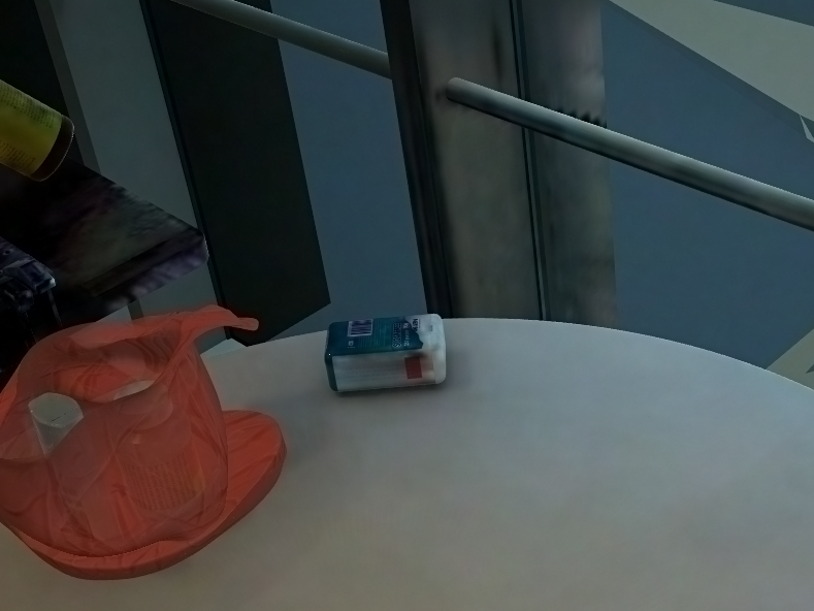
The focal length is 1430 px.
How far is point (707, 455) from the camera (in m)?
1.070
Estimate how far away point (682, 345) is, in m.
1.186
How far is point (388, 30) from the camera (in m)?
1.873
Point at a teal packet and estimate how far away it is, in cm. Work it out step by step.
Pixel: (412, 345)
Endpoints: (324, 357), (445, 347)
Span in the image = √((445 − 324)² + (357 − 347)²) = 121 px
Actual span ≈ 9.7 cm
Distance from the camera = focal length × actual span / span in the image = 1430 × 9.7 / 121 = 114.6 cm
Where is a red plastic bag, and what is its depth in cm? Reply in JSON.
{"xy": [183, 442], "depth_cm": 97.5}
